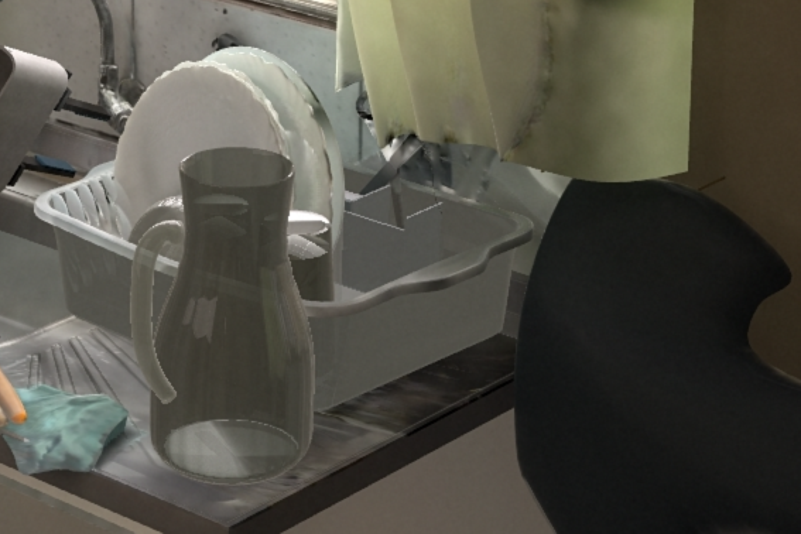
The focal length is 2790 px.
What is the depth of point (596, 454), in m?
2.606
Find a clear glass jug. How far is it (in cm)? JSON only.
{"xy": [242, 420], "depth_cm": 245.6}
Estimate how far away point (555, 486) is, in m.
2.667
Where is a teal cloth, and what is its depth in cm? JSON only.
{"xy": [68, 438], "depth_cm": 255.4}
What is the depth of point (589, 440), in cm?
260.9
